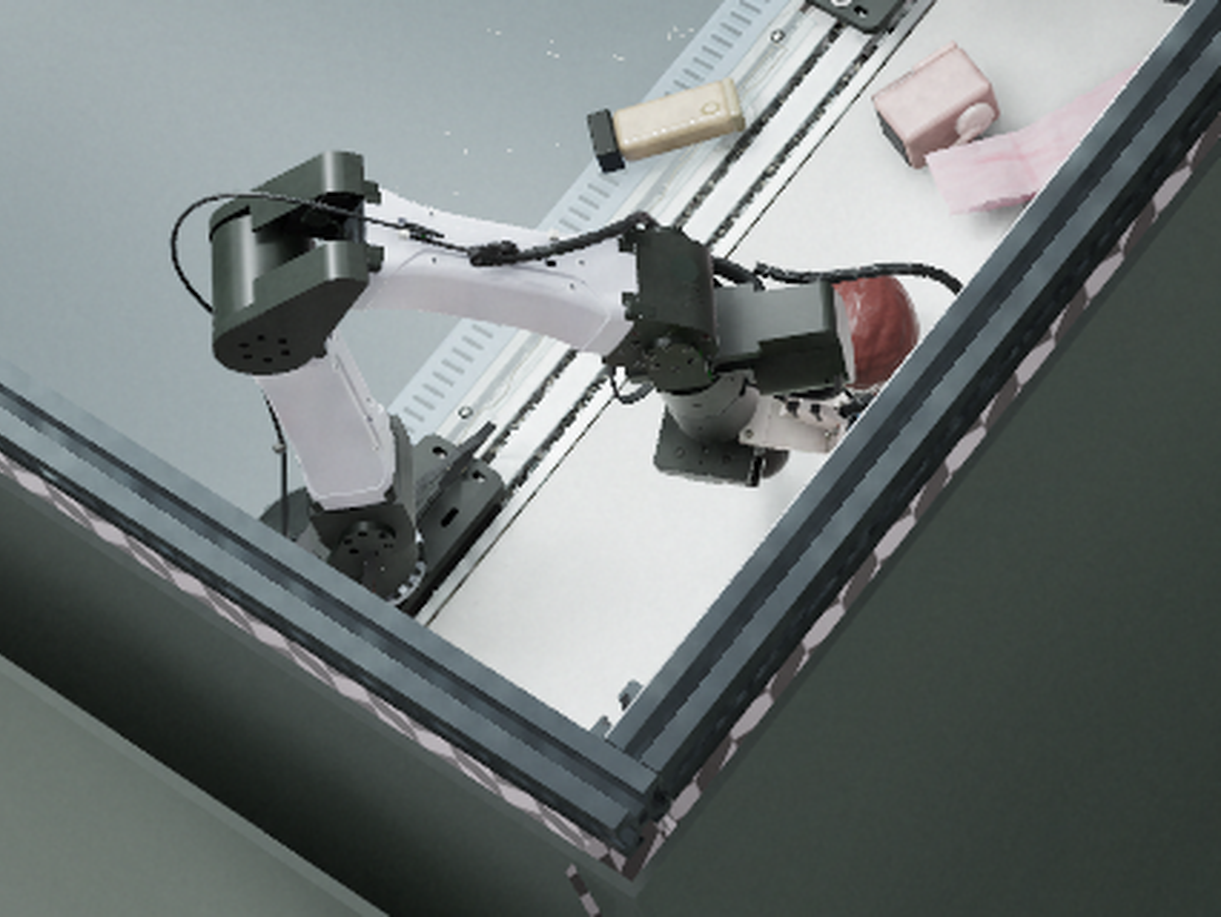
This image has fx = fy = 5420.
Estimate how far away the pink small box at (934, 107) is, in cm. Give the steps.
Actual span ≈ 7.8 cm
Edge pixels: (888, 141), (982, 74)
Span in the image = sqrt((982 - 888)^2 + (141 - 74)^2) = 115 px
Depth = focal length * actual span / span in the image = 5420 * 7.8 / 115 = 367.6 cm
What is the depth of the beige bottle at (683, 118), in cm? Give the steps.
Actual span ≈ 8.7 cm
Edge pixels: (616, 138), (739, 102)
Span in the image = sqrt((739 - 616)^2 + (138 - 102)^2) = 128 px
Depth = focal length * actual span / span in the image = 5420 * 8.7 / 128 = 368.4 cm
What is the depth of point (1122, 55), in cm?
368.6
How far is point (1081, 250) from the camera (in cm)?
225.9
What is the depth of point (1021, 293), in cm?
224.7
